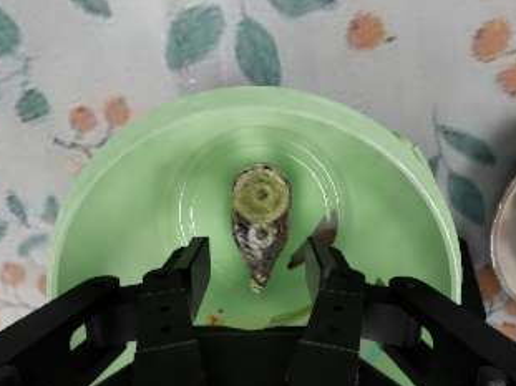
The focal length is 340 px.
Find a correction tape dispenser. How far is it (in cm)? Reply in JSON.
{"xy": [251, 214], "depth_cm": 21.4}
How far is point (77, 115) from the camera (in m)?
0.213
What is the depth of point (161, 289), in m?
0.104
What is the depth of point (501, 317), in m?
0.252
